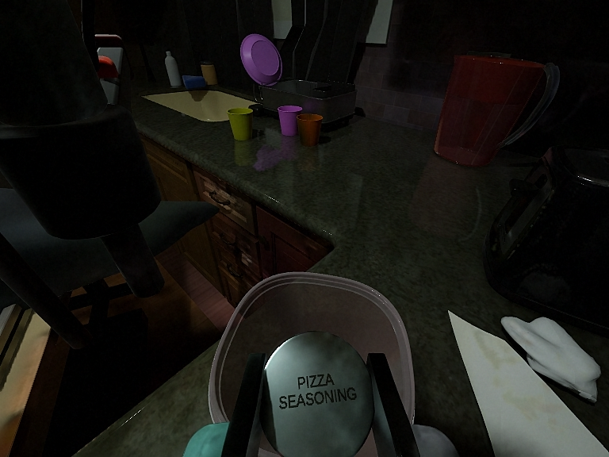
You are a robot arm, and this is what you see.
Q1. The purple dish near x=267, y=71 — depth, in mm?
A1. ~1020 mm

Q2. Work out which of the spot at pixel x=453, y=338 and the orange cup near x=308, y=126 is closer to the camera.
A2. the spot at pixel x=453, y=338

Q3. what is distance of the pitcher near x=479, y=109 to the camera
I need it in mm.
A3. ~652 mm

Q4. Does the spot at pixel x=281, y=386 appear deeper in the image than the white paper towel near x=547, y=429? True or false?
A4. false

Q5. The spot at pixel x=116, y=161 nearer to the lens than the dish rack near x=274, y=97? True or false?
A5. true

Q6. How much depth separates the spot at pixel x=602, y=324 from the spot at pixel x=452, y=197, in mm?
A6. ~280 mm

